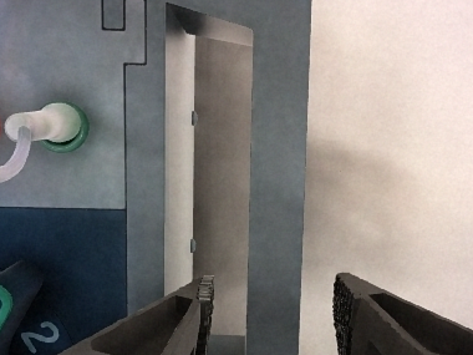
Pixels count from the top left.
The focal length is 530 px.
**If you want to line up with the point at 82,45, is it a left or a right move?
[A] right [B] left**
[B]

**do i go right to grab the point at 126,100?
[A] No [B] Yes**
[A]

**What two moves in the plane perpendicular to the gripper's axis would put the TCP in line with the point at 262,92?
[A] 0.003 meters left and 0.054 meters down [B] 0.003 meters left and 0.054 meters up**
[B]

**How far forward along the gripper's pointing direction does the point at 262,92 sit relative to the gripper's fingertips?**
0.011 meters

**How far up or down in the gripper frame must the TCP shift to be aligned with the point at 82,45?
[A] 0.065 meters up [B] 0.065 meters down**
[A]

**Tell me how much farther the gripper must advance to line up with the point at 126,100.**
0.010 meters

